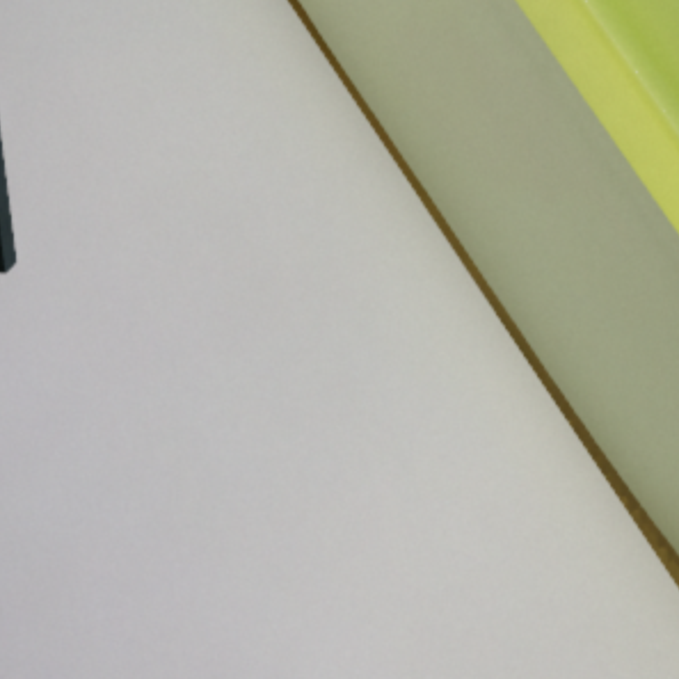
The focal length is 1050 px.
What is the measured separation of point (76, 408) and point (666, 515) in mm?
156

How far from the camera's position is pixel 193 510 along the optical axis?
0.197 meters

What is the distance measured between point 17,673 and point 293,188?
0.122 m

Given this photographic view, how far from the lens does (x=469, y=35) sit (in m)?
0.243

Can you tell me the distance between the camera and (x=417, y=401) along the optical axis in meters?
0.244

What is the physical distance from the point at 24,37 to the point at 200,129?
0.139ft

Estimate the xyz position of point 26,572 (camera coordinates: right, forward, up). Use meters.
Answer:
(-0.048, 0.175, -0.035)

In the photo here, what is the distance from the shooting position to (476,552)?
0.235 meters

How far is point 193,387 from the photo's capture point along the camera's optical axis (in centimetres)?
20.8

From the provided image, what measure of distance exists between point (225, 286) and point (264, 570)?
5.8 centimetres

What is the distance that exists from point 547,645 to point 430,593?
0.109 ft

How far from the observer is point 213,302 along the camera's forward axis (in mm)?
220

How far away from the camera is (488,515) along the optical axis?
242mm

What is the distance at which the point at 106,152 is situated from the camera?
8.61 inches

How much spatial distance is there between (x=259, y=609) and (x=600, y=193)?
0.117 meters

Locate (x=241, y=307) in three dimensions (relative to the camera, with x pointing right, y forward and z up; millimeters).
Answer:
(-20, 223, 7)

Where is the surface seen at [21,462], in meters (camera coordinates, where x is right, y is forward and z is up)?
(-0.052, 0.181, -0.019)

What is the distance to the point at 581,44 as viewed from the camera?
221mm
